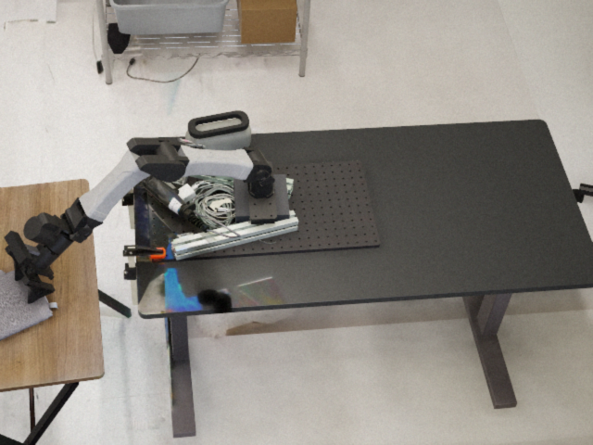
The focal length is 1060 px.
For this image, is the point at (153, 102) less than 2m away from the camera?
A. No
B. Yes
A
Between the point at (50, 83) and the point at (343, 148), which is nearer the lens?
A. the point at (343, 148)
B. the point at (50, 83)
A
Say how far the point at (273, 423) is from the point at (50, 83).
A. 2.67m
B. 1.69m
B
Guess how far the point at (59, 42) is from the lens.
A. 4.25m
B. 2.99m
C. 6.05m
A
